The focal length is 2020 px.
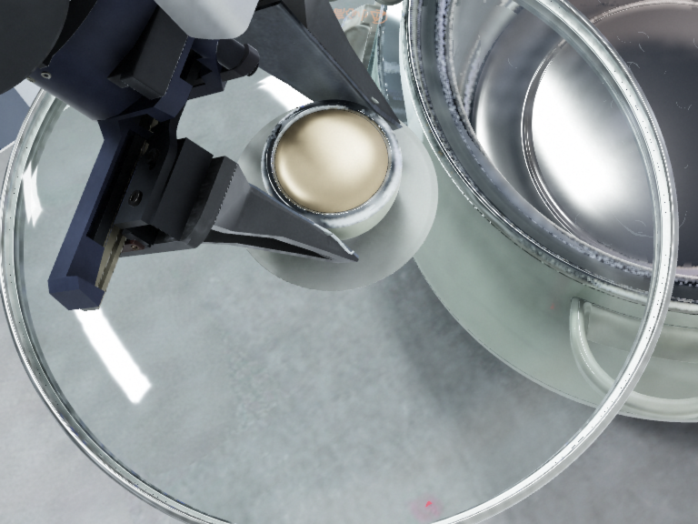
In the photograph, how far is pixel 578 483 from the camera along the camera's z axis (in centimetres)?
84.6

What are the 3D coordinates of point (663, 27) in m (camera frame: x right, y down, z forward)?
(0.137, -0.102, 0.878)

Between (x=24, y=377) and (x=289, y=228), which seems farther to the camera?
(x=24, y=377)

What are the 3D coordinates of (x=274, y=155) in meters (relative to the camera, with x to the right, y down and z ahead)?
(-0.024, -0.035, 0.653)

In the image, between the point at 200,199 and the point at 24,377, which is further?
the point at 24,377

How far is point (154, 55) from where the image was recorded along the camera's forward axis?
57.8 centimetres

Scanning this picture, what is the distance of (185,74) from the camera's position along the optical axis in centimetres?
60.4

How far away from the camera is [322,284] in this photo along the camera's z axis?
2.175 ft

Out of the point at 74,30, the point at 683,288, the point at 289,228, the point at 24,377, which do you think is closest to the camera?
the point at 74,30

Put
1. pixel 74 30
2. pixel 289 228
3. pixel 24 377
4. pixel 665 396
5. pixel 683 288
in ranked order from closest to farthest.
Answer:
pixel 74 30 → pixel 289 228 → pixel 683 288 → pixel 665 396 → pixel 24 377

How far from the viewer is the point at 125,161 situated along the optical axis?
0.601 metres

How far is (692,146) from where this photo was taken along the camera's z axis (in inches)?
33.58

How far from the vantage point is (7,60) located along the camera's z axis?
51.2 cm

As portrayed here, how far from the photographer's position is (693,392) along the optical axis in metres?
0.794

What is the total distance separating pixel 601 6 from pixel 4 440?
0.319m

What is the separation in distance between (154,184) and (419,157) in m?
0.124

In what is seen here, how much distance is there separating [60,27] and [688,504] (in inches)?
16.72

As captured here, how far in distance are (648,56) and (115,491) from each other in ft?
0.963

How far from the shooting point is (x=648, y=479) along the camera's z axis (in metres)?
0.846

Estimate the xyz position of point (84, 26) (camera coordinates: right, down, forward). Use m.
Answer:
(-0.075, -0.067, 0.574)

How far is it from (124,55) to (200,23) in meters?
0.052

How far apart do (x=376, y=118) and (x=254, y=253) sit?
0.200 feet

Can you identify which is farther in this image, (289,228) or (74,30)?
(289,228)
